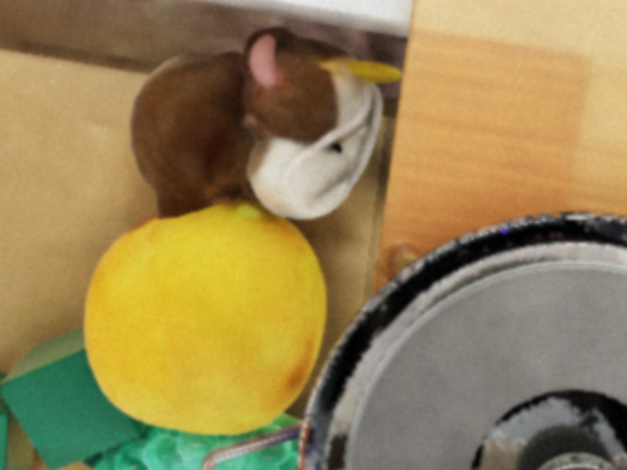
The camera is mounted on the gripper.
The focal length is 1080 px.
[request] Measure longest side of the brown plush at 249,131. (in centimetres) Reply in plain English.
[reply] It measures roughly 6.1 centimeters.
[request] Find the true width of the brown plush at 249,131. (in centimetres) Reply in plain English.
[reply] 4.1 centimeters wide.
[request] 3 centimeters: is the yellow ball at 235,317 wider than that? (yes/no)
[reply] Yes.
